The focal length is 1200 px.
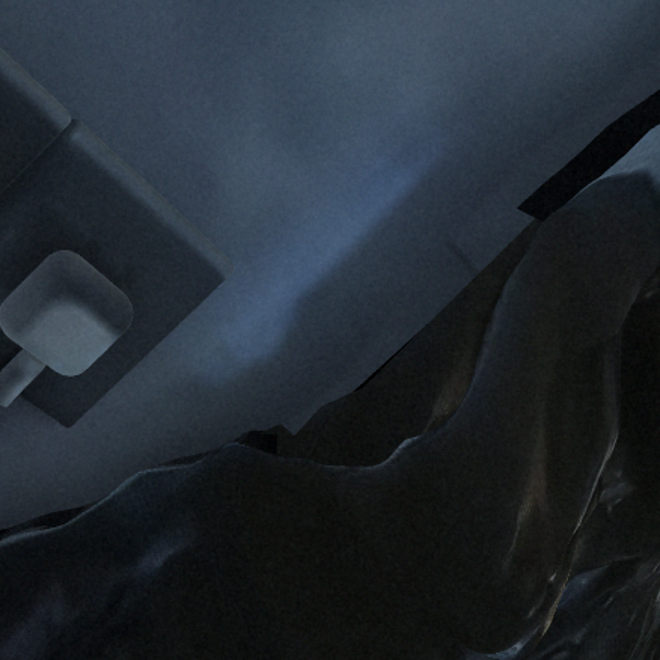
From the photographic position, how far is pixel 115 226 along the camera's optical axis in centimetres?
44.5

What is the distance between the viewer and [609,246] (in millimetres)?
480

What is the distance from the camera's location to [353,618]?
0.513 meters

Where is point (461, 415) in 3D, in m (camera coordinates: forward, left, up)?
(0.474, -0.052, -0.034)

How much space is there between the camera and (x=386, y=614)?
0.510 metres

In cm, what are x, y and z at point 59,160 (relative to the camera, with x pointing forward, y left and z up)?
(42.5, 9.5, 5.9)

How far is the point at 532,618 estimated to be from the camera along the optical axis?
1.661ft

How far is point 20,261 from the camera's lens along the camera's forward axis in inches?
17.24

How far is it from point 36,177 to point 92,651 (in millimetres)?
219

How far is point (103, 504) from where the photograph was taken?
0.489 meters

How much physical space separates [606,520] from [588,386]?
11.4cm

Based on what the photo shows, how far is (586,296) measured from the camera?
0.482 meters

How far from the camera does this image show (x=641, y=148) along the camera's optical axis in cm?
47.1

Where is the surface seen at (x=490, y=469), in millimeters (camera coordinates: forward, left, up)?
(478, -64, -56)

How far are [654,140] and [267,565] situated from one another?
23.2cm

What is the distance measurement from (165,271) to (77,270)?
0.041m
